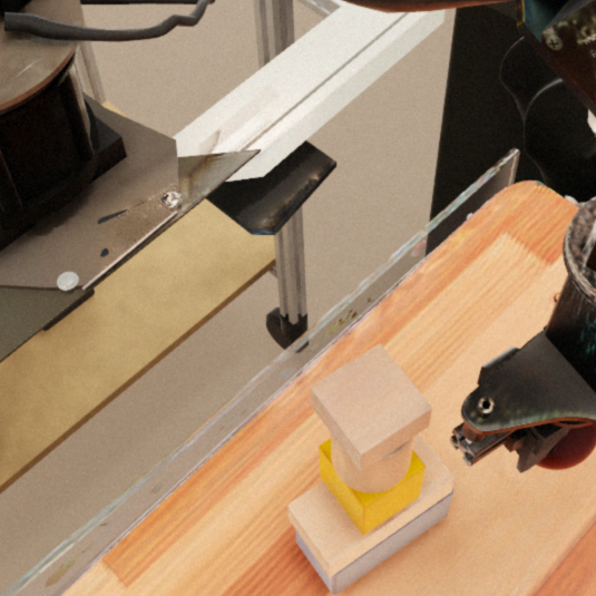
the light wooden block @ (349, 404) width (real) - 3 cm
